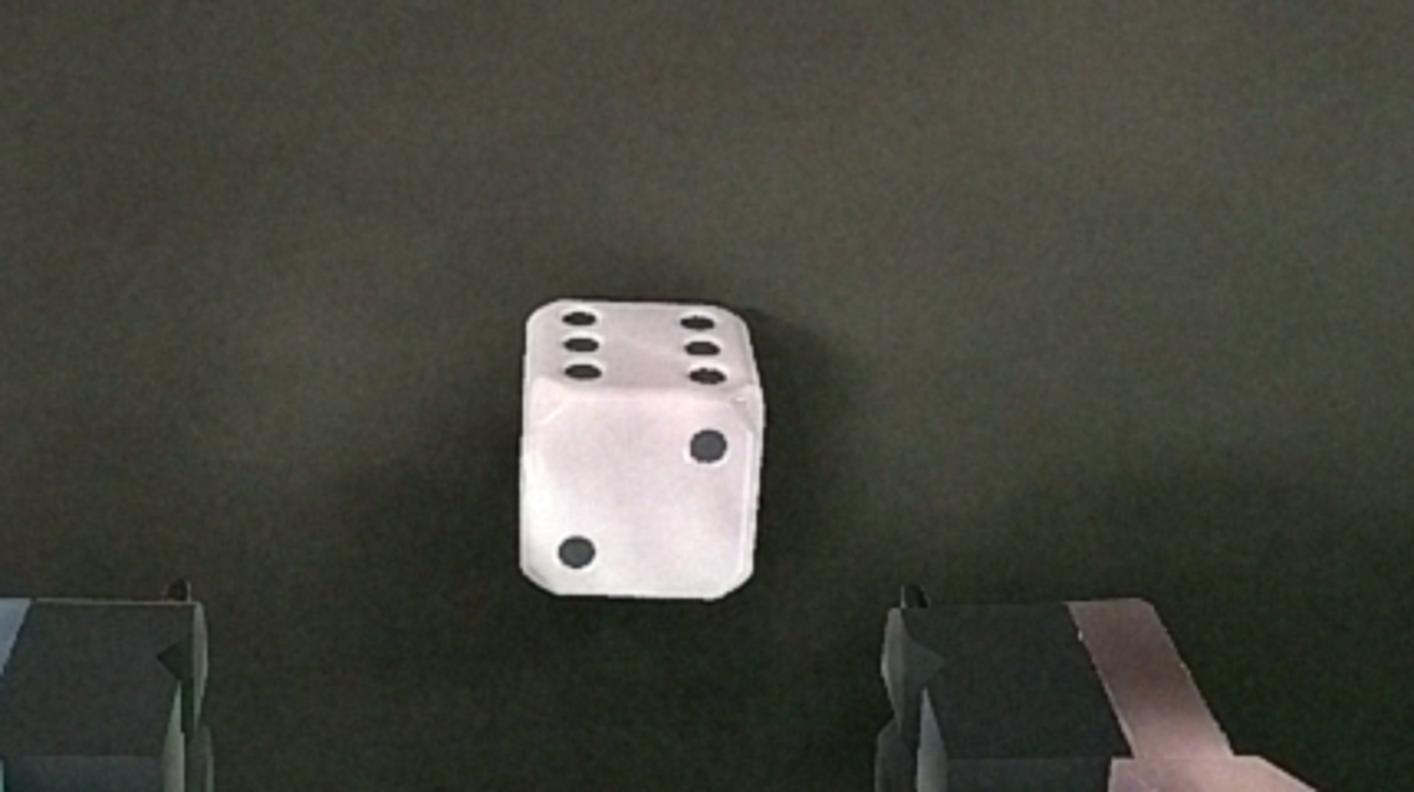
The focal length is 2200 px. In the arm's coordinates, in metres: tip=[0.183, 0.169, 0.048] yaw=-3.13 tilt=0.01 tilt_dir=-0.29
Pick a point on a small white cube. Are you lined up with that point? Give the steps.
Small white cube: at (619, 428)
Going straight down, the gripper lands at: (538, 534)
Gap right in the picture: about 0.005 m
Gap up in the picture: about 0.008 m
Picture right, in the arm's axes = (cos(yaw), sin(yaw)) = (cos(-3.13), sin(-3.13)) = (-1.000, -0.012)
Picture up, in the arm's axes = (-sin(yaw), cos(yaw)) = (0.012, -1.000)
Move = gap right * picture right + gap up * picture up = 0.005 * (-1.000, -0.012) + 0.008 * (0.012, -1.000) = (-0.005, -0.008) m
Goal = tip + move = (0.183, 0.169) + (-0.005, -0.008) = (0.178, 0.161) m
Length of the move = sqrt((-0.005)^2 + (-0.008)^2) = 0.009 m
Lined up (within 0.02 m)? 0.009 < 0.02, so yes
